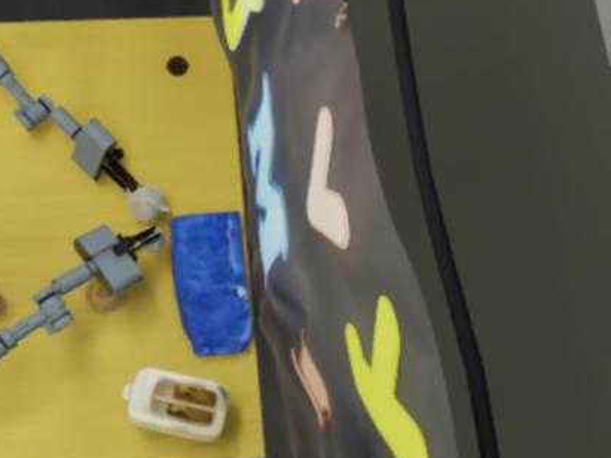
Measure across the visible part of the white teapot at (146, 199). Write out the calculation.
True size ≈ 9.4 cm
Endpoints: (129, 208), (163, 191)
Size in pixels = sqrt((163 - 129)^2 + (208 - 191)^2) = 38 px
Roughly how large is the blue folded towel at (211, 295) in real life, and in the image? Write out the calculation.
True size ≈ 36.6 cm
Endpoints: (203, 214), (218, 355)
Size in pixels = sqrt((218 - 203)^2 + (355 - 214)^2) = 142 px
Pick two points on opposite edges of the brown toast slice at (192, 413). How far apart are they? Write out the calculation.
True size ≈ 10.6 cm
Endpoints: (168, 408), (212, 418)
Size in pixels = sqrt((212 - 168)^2 + (418 - 408)^2) = 45 px
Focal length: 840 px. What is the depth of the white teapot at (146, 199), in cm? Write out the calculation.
Depth = focal length * true size / size in pixels = 840 * 9.4 / 38 = 207.8 cm
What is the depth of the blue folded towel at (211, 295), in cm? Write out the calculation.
Depth = focal length * true size / size in pixels = 840 * 36.6 / 142 = 216.5 cm
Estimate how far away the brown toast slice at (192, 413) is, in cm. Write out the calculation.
Depth = focal length * true size / size in pixels = 840 * 10.6 / 45 = 197.9 cm
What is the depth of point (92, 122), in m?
2.066
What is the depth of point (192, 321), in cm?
208.9
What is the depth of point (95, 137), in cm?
205.7
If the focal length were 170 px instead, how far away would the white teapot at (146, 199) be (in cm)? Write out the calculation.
Depth = focal length * true size / size in pixels = 170 * 9.4 / 38 = 42.1 cm
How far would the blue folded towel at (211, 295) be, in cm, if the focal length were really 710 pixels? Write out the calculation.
Depth = focal length * true size / size in pixels = 710 * 36.6 / 142 = 183.0 cm
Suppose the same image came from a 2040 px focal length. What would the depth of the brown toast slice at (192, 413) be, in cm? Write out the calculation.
Depth = focal length * true size / size in pixels = 2040 * 10.6 / 45 = 480.5 cm
